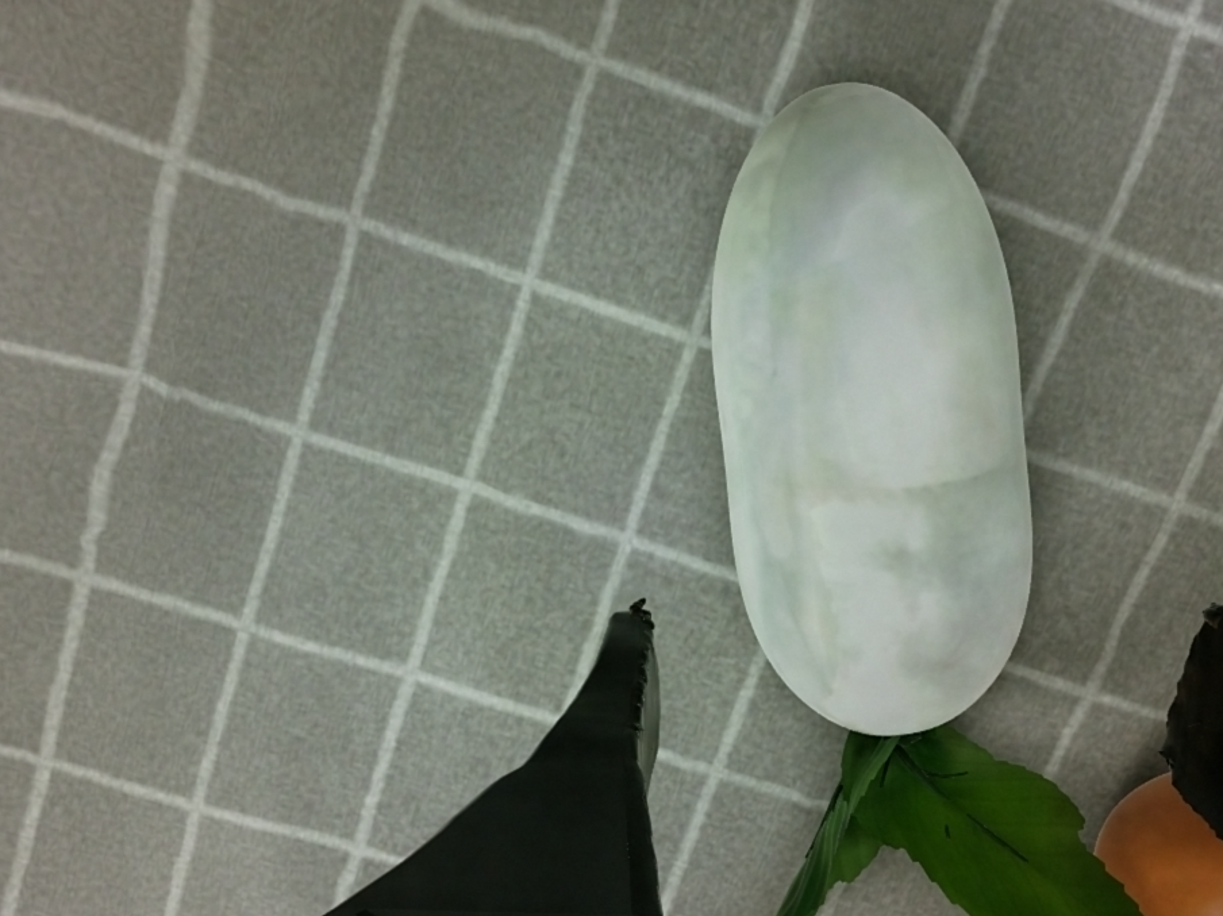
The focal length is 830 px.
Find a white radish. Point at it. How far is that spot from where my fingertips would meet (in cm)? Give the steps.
Where the fingertips would meet: pixel (919, 669), depth ≈ 12.2 cm
White radish: pixel (888, 393), depth ≈ 14.1 cm
Forward = object depth - fingertip depth = 14.1 - 12.2 = 1.9 cm
Right of the fingertips ≈ 0.1 cm
Down from the fingertips ≈ -4.3 cm
Straight-line distance = √(forward² + right² + down²) = √(1.9² + 0.1² + (-4.3)²) = 4.7 cm
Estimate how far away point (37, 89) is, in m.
0.17
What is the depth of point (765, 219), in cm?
14.6
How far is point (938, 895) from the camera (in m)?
0.21
